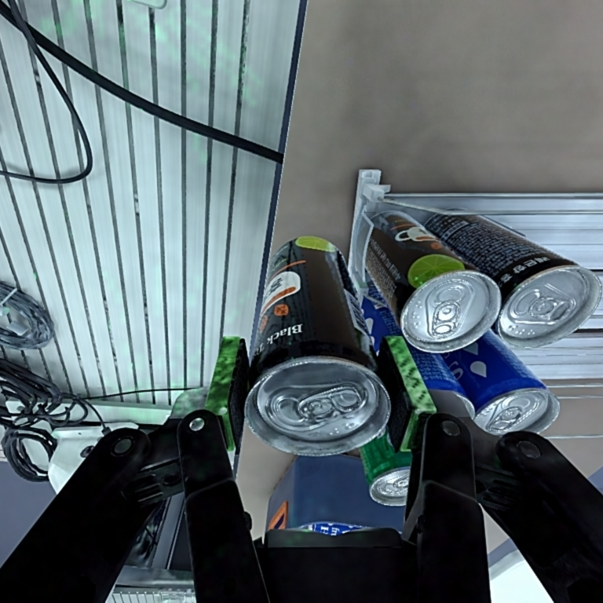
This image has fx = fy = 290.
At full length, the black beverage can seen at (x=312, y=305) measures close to 10.3cm.
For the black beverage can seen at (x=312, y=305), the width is 4.9cm.
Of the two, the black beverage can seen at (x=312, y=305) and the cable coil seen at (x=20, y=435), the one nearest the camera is the black beverage can.
